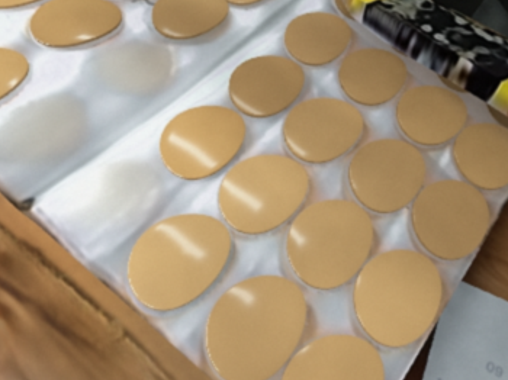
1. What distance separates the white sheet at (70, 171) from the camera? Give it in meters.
approximately 0.189 m
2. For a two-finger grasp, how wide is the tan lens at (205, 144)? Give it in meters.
approximately 0.040 m
